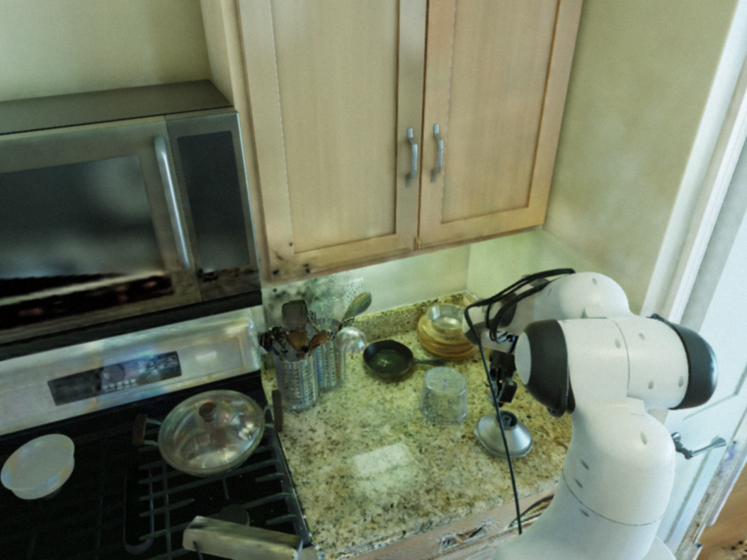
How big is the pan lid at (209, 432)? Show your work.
Physical size: about 26.9 cm
Edges: (162, 456), (259, 407)
Apparent size = sqrt((259 - 162)^2 + (456 - 407)^2) = 109 px
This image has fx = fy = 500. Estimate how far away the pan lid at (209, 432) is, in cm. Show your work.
Distance from the camera = focal length * physical size / apparent size = 500 * 26.9 / 109 = 123.4 cm
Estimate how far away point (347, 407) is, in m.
1.44
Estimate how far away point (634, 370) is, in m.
0.57
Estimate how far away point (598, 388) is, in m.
0.58
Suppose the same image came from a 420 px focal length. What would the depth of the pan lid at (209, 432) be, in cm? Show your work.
Distance from the camera = focal length * physical size / apparent size = 420 * 26.9 / 109 = 103.7 cm
